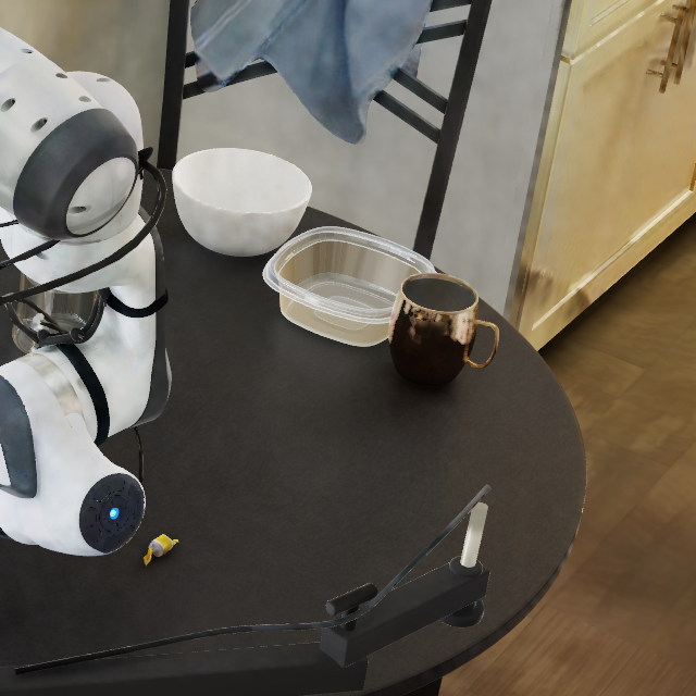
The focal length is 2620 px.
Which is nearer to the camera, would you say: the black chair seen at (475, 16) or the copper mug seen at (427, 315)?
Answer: I'd say the copper mug.
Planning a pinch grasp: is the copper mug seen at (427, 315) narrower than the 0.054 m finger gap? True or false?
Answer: false
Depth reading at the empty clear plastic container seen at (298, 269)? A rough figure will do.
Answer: Roughly 3.0 m from the viewpoint.
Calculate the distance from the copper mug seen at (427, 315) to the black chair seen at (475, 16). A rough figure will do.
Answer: Best guess: 0.9 m.
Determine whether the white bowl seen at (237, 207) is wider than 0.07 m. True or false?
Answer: true
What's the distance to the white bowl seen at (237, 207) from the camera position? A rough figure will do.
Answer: 3.1 m from the camera.
